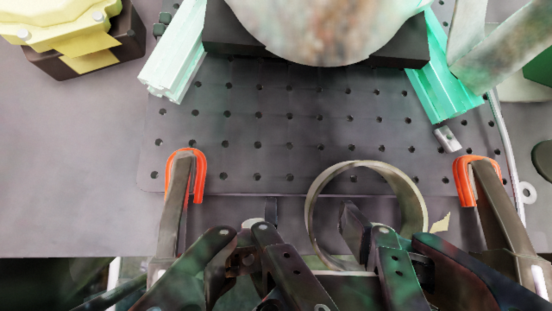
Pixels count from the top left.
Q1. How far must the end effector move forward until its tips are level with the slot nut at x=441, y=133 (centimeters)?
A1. Estimated 3.9 centimeters.

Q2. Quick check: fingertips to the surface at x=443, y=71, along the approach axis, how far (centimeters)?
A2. Approximately 3.9 centimeters.

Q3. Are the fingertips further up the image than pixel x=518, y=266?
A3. Yes.

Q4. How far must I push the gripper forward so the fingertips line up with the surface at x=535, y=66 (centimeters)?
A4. Estimated 7.5 centimeters.

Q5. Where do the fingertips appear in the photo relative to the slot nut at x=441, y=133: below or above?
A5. The fingertips appear below the slot nut at x=441, y=133 in the photo.

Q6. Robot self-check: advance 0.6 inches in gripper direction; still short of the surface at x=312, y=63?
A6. Yes

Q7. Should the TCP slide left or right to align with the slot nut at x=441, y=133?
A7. Right, as far as I can tell.

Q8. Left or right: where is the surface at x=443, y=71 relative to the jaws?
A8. The answer is right.

